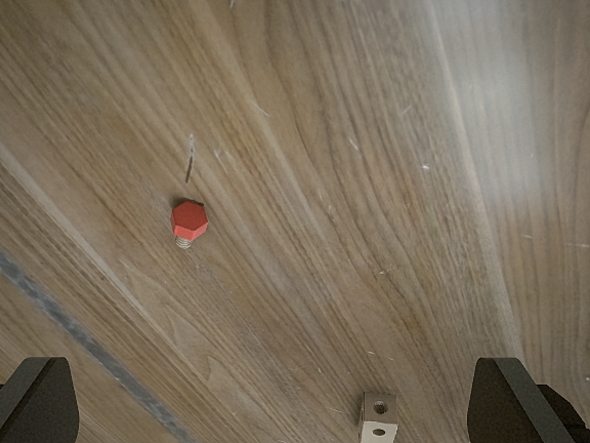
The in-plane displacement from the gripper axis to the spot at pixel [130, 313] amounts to 0.133 m left and 0.161 m down.
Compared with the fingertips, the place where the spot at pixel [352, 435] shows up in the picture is lower.
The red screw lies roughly 0.232 m from the fingertips.
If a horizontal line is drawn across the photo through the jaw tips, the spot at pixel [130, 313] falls above it.
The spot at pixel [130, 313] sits 0.345 m from the gripper's fingertips.
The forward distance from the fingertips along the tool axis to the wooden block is 0.245 m.
